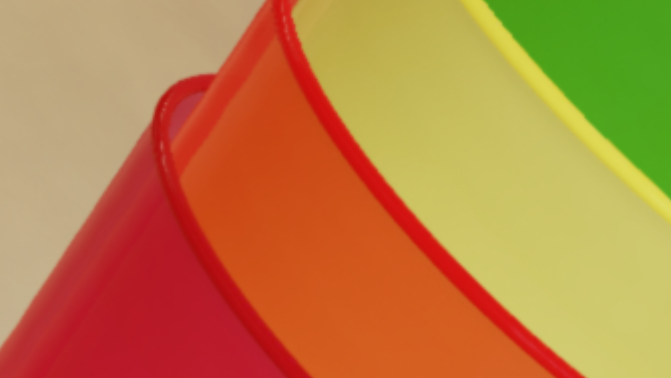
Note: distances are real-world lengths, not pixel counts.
**How far are the spot at pixel column 69, row 107 and the spot at pixel column 13, row 262 from each other? Round it. Tell me briefly.**
roughly 0.06 m

**How much distance separates the camera from the spot at pixel column 23, row 103? Round it. Tell me briefly.**
Roughly 0.60 m.

**What is the Euclidean distance between the spot at pixel column 23, row 103 and the spot at pixel column 9, row 214? Round it. Answer in a sentence.**
That's roughly 0.04 m.

**Depth of the spot at pixel column 69, row 107 from the viewer? Round it. Answer in a sentence.**
It's roughly 0.62 m from the lens.

